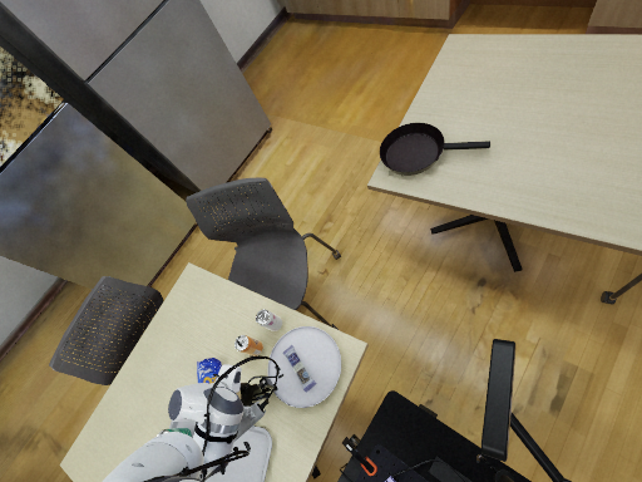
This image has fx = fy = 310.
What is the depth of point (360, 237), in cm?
203.4
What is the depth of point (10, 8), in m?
1.312
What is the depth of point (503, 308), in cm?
161.8
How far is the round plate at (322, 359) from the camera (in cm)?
101.4
